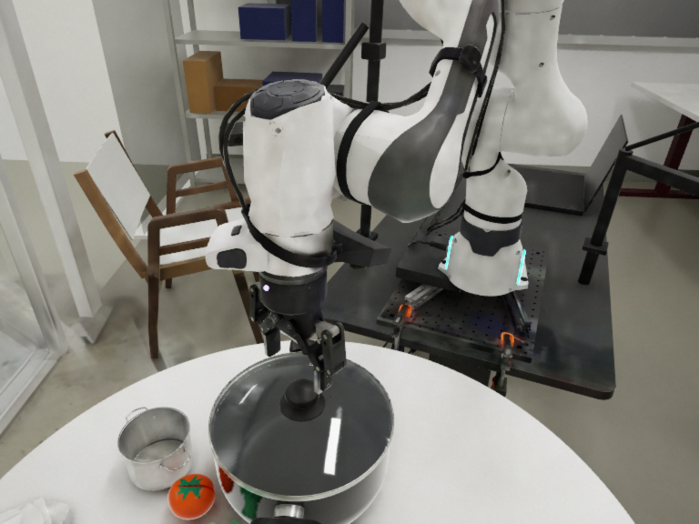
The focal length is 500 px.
(1) What is the depth value of point x=455, y=166 (inches)? Leave out the unit.
Solution: 19.3
(2) Estimate the camera's range to the wooden chair @ x=109, y=183. (Unit: inches) Leave out the unit.
Solution: 70.0
(3) I'd like to know the distance between point x=248, y=139 and the glass pot lid @ x=320, y=459. (Unit: inches) Leave out the unit.
Solution: 15.1
(4) The toy tomato @ x=187, y=481 vs point x=358, y=163, which is nearer the lens?
Solution: point x=358, y=163
